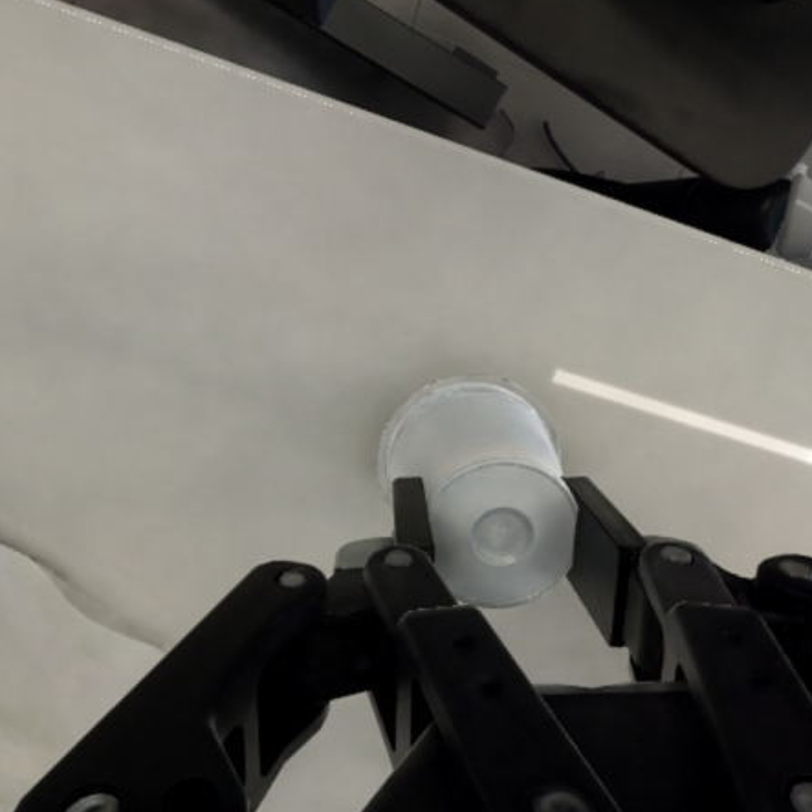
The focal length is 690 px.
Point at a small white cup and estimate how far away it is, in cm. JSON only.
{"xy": [490, 433], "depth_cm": 16.2}
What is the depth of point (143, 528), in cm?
22.5
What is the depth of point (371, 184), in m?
0.201
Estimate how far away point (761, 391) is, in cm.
22.5
